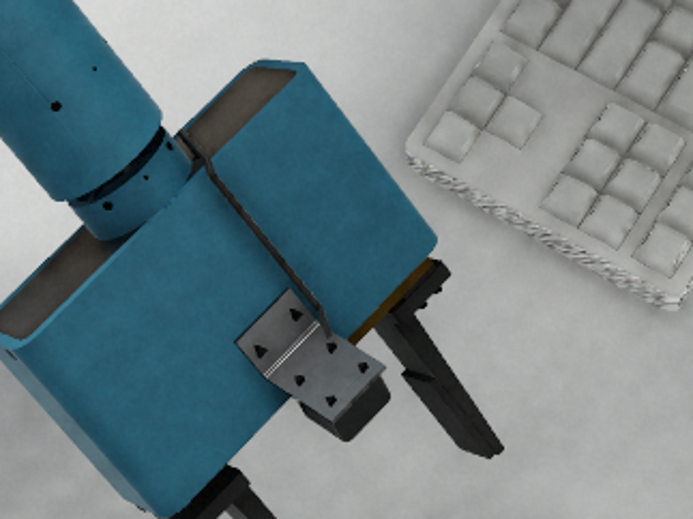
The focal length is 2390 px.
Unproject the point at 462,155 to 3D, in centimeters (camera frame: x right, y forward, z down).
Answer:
(4.9, 101.4, -4.4)

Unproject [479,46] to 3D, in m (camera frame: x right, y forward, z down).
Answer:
(0.058, 1.033, -0.092)

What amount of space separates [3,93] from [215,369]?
12.0 centimetres

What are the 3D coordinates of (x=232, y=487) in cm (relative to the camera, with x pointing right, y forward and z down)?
(-3.9, 82.6, 7.9)

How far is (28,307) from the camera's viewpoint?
0.80 metres

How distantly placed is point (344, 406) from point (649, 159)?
0.841 ft

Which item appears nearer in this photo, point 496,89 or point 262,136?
point 262,136

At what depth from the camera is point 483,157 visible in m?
1.01

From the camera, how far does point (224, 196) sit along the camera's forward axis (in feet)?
2.63

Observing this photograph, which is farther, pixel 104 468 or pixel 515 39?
pixel 515 39

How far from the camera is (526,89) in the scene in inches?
40.31

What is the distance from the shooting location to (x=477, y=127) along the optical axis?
1023mm

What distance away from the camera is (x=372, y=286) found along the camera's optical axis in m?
0.84

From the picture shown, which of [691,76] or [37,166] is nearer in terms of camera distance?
[37,166]

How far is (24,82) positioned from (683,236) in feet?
1.07

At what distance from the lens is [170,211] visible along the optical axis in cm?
79.8

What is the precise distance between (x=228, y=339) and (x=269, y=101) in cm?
8.2

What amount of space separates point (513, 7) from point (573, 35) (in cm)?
3.2

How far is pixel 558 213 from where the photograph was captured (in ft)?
3.28

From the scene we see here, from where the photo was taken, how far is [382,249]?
0.84 metres
